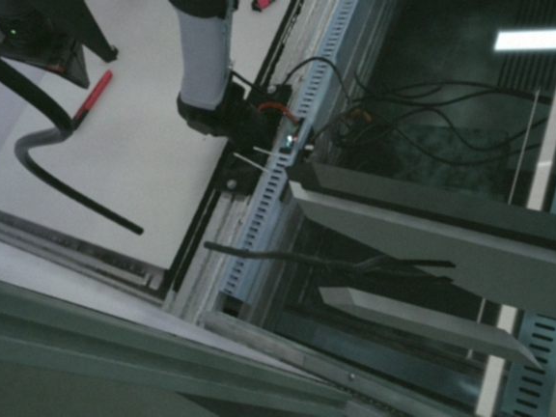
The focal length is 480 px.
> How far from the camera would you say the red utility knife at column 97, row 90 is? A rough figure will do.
The red utility knife at column 97, row 90 is at a depth of 106 centimetres.
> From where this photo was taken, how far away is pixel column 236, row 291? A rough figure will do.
Pixel column 236, row 291 is at a depth of 67 centimetres.
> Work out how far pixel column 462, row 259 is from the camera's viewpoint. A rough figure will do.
In this image, the depth of pixel column 462, row 259 is roughly 17 centimetres.
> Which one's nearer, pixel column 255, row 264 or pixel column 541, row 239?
Of pixel column 255, row 264 and pixel column 541, row 239, nearest the camera position is pixel column 541, row 239.
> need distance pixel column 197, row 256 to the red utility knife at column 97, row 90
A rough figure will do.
As the crow flies, pixel column 197, row 256 to the red utility knife at column 97, row 90 is 54 centimetres.
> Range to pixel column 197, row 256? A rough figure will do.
Along the camera's viewing axis, pixel column 197, row 256 is 74 centimetres out.
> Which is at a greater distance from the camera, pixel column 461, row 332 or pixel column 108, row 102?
Of pixel column 461, row 332 and pixel column 108, row 102, the one with the larger depth is pixel column 108, row 102.
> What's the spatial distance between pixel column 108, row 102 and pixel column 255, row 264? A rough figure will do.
A straight line from pixel column 108, row 102 to pixel column 255, row 264 would be 57 centimetres long.
